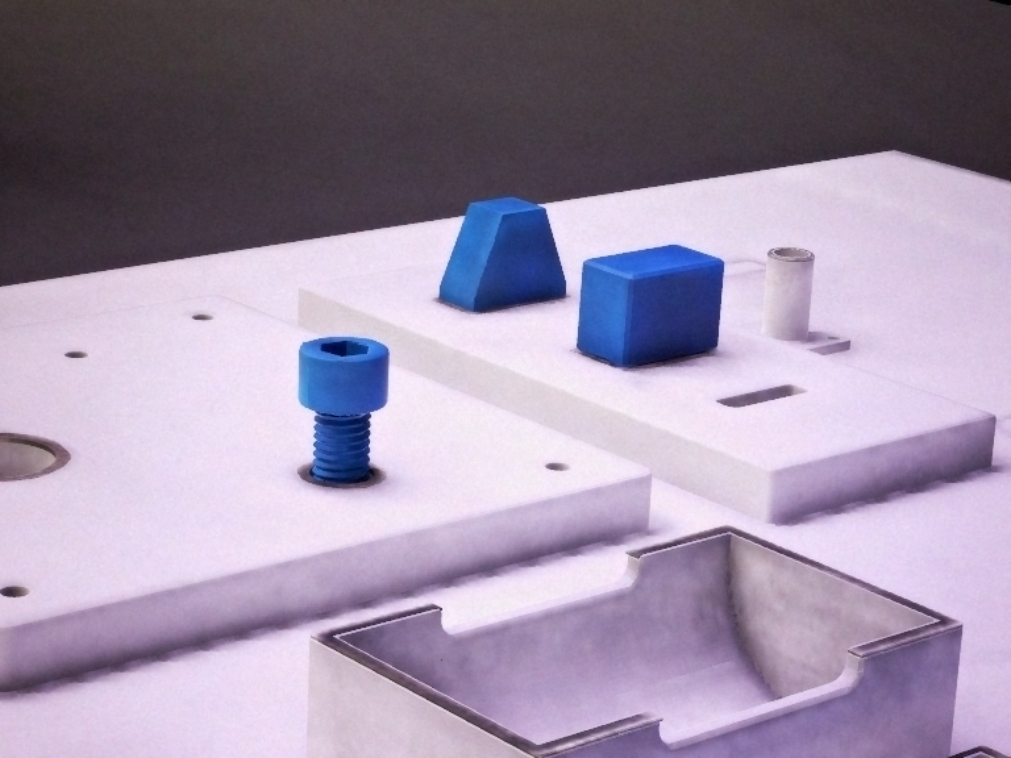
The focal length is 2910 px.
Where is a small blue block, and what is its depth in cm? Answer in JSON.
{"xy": [506, 232], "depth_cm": 49.6}
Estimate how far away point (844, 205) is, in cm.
62.1
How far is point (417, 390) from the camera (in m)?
0.45
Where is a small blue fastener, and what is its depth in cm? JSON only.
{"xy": [337, 379], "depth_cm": 40.1}
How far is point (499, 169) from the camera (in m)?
0.67
